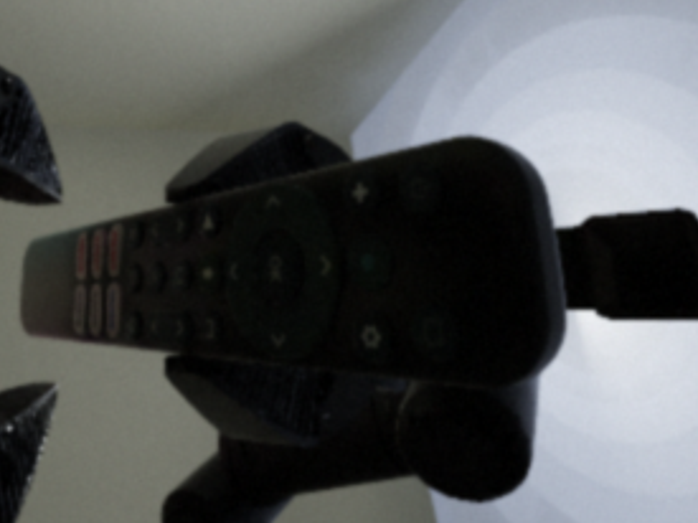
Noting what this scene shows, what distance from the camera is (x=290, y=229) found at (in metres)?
0.11

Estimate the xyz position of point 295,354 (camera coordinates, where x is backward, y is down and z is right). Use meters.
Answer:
(-0.111, 0.016, -0.011)

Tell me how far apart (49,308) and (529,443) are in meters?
0.28

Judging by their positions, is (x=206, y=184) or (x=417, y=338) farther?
(x=206, y=184)

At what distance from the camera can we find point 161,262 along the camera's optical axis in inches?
5.74

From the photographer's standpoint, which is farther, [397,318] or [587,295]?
[587,295]

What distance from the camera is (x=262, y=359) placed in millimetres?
121

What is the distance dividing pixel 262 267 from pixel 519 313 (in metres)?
0.05

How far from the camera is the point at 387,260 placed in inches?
3.82

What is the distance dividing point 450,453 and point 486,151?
308 mm

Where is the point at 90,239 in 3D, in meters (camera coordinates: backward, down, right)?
(-0.177, -0.008, -0.084)

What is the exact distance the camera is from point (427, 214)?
0.09m

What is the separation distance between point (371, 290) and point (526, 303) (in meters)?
0.03

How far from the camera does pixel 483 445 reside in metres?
0.36

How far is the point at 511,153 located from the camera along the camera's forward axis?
87 millimetres

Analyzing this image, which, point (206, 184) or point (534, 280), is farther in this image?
point (206, 184)

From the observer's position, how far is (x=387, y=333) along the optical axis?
9.7 cm

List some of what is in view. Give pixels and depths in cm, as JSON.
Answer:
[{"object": "slim black remote", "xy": [409, 234], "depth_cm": 9.5}]
